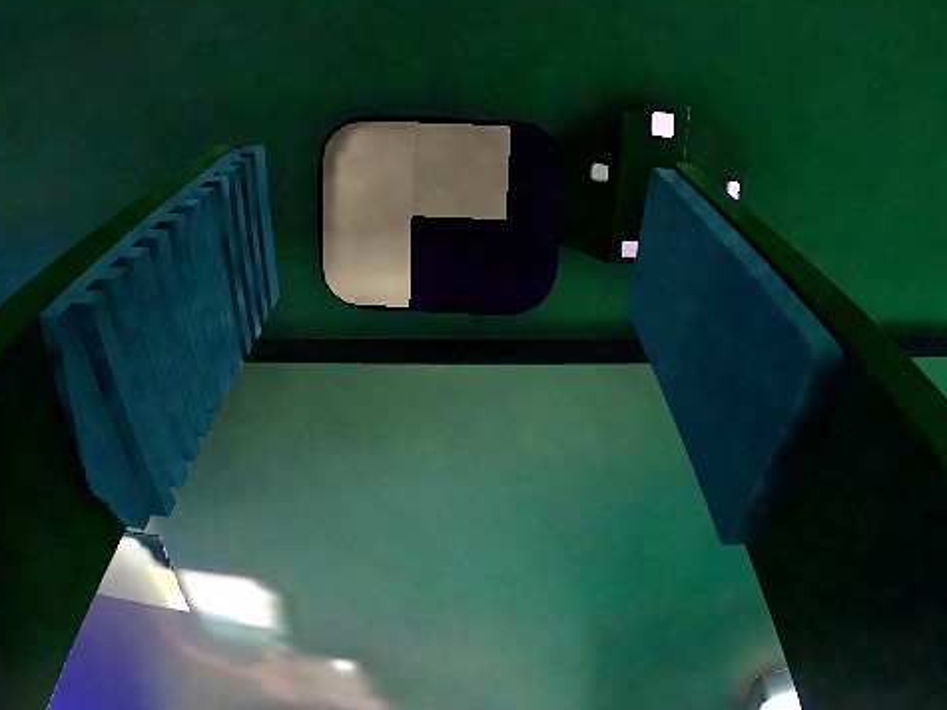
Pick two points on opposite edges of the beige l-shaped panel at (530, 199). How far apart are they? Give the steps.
Actual span ≈ 3.4 cm
Edge pixels: (529, 123), (533, 308)
Span in the image = √((533 - 529)² + (308 - 123)²) = 185 px
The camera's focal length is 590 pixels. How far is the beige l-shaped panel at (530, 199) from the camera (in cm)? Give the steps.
Distance from the camera = focal length · actual span / span in the image = 590 · 3.4 / 185 = 10.8 cm
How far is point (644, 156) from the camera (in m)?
0.10
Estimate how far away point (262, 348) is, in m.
0.11
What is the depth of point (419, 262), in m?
0.11
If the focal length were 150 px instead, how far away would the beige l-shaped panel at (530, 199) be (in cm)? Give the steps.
Distance from the camera = focal length · actual span / span in the image = 150 · 3.4 / 185 = 2.8 cm
